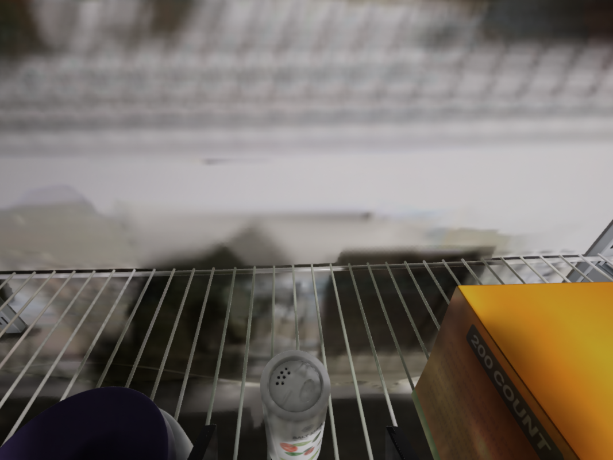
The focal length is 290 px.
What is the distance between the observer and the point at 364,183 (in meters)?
0.338

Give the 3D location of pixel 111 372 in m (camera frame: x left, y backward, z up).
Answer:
(0.381, -0.546, -0.276)

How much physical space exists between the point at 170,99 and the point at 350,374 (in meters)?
0.579

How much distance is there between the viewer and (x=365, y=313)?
1.592 feet

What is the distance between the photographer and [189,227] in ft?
1.168

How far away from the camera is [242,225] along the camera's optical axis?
0.360 metres

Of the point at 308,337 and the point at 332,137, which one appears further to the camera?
the point at 308,337

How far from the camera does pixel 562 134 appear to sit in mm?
321

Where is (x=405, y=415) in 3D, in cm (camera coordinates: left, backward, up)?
(-24.2, -74.5, -46.0)

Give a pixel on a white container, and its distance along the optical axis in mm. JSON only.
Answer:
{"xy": [299, 406], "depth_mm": 163}

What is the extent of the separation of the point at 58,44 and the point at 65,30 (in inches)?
0.58

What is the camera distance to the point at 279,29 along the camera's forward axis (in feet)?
0.797

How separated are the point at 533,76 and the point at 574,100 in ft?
0.182

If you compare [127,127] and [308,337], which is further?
[308,337]

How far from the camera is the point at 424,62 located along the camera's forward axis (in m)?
0.269

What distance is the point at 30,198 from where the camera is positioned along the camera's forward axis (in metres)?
0.314
